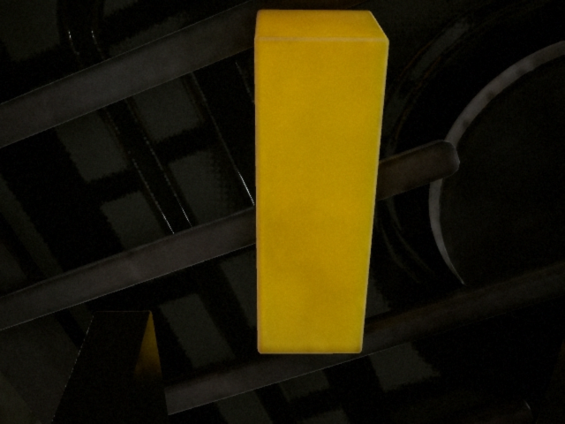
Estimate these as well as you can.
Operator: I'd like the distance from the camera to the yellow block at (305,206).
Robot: 14.7 cm
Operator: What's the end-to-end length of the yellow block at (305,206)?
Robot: 8.4 cm
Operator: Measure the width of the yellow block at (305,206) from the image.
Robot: 2.7 cm
